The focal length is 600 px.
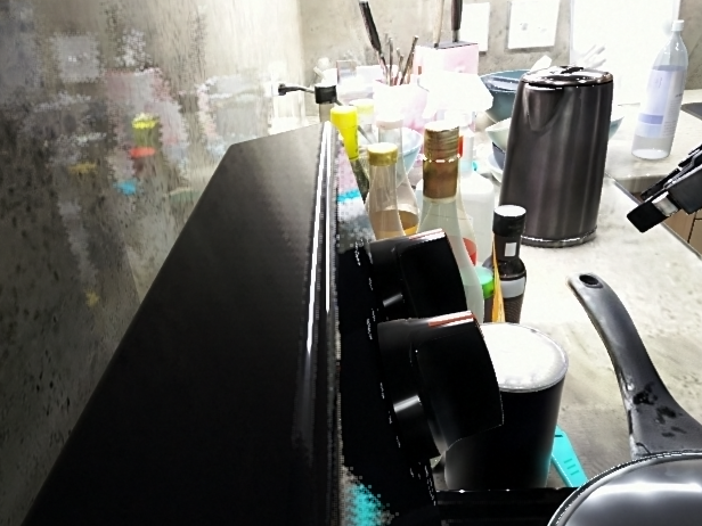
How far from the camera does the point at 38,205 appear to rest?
21.8 centimetres

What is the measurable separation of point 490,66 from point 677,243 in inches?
36.49

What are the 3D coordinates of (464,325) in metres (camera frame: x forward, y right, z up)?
(0.208, 0.039, -0.022)

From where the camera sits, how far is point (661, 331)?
71.7 cm

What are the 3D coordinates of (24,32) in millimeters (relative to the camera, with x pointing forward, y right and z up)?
(218, -120, 84)

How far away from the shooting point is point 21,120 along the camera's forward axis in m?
0.211

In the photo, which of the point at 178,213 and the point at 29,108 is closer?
the point at 29,108

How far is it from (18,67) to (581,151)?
78.6 centimetres

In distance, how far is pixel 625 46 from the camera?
63.16 inches

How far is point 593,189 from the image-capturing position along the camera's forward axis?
895 mm

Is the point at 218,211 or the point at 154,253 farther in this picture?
the point at 154,253

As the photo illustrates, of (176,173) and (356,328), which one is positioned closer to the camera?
(356,328)

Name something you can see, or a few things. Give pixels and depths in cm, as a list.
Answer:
- water bottle (662,88): 118.5 cm
- electric kettle (558,118): 84.5 cm
- black frying pan (666,427): 40.6 cm

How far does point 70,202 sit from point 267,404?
0.552ft

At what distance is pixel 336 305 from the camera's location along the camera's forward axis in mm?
160

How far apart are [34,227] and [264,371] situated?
0.440ft

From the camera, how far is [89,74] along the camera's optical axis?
0.272 m

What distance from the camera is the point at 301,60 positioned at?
1.667 m
